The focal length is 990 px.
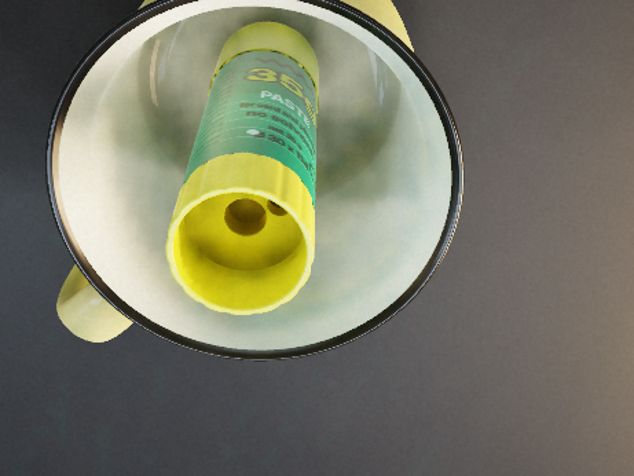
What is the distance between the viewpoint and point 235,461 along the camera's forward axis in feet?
1.24

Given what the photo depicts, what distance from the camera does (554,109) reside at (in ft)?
1.02

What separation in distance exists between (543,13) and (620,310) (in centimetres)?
11.3

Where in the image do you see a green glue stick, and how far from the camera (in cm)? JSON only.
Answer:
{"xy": [260, 165], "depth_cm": 20.1}

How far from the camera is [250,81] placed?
0.24m

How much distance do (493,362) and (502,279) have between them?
0.04m

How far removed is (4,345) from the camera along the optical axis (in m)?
0.35

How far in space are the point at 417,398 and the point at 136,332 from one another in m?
0.10

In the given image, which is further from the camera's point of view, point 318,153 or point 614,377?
point 614,377

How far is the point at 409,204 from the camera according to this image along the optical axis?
0.25 meters

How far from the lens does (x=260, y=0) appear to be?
8.36 inches

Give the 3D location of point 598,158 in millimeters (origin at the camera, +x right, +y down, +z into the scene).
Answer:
(92, -26, 319)

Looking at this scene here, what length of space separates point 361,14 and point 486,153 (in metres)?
0.12

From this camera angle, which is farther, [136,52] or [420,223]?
[136,52]

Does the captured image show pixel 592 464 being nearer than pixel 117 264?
No

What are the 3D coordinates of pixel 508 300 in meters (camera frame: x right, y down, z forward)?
(0.067, 0.022, 0.344)

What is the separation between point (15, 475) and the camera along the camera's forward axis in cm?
38.2

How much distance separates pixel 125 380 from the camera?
0.36m
